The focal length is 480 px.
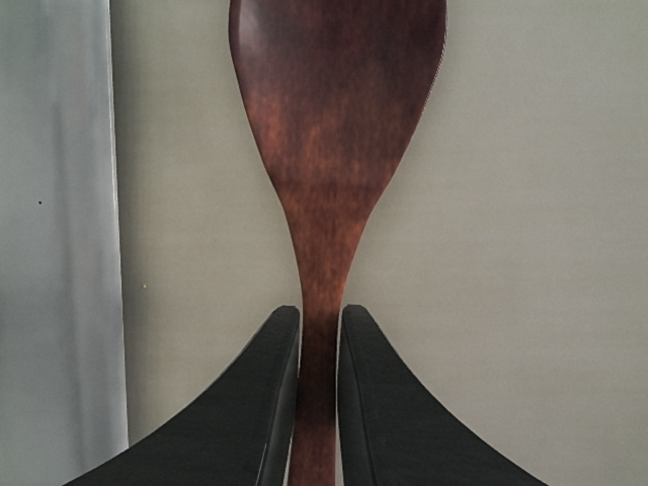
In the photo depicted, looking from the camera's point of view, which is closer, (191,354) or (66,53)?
(66,53)

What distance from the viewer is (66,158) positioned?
0.129 metres

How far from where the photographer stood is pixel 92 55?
0.385 ft

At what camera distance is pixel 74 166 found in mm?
127

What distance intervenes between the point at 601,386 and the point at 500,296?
0.044 meters

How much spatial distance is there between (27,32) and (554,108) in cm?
14.2

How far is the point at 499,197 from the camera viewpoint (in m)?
0.136

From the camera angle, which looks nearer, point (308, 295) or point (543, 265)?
point (308, 295)

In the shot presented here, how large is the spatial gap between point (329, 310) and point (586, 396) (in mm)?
98

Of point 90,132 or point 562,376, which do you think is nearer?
point 90,132

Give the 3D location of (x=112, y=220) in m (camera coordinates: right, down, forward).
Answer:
(-0.056, -0.006, 0.126)

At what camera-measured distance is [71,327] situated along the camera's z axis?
0.462 ft

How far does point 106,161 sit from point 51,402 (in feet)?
0.260

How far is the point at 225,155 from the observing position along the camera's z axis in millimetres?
135

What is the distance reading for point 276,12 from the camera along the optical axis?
0.315ft

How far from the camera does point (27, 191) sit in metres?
0.133

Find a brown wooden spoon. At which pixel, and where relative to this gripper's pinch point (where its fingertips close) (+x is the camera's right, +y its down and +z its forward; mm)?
(356, 93), offset (8, -55, -14)

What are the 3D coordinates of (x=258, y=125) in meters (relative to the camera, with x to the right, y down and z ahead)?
(-0.013, -0.024, 0.098)
